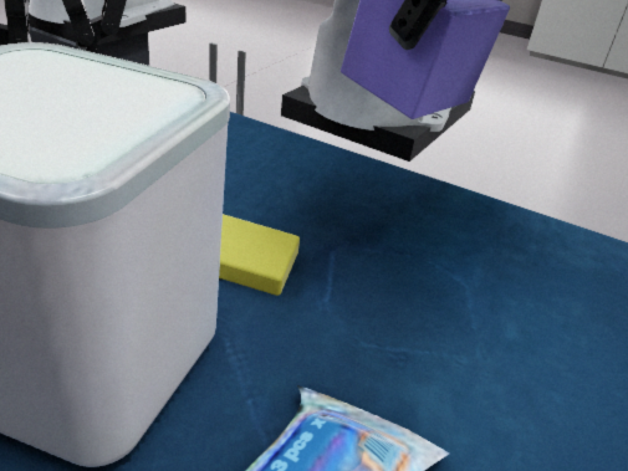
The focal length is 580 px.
A straight line from the purple cube at (447, 46) to the spot at pixel (121, 182) would be 23.3 cm long.
Looking through the camera, the purple cube at (447, 46) is about 36.1 cm away.
Of the spot at pixel (519, 225) and the spot at pixel (489, 462), the one in front from the camera's view is the spot at pixel (489, 462).
